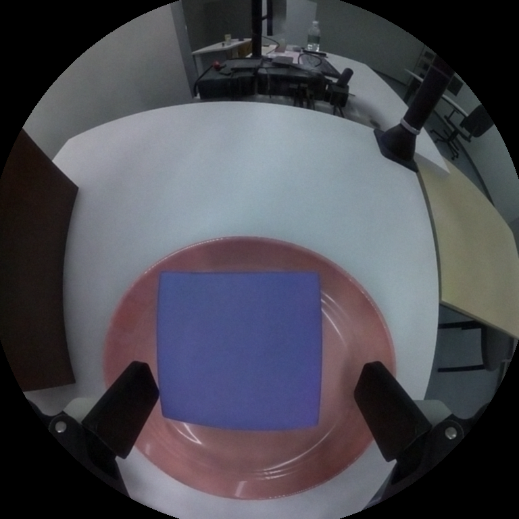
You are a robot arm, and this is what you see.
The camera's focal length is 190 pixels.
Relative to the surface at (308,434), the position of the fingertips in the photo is higher.
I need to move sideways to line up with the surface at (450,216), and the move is 38.3 cm to the right.
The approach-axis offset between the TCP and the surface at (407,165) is 12.6 cm.
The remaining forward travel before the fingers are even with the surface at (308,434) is 0.6 cm.
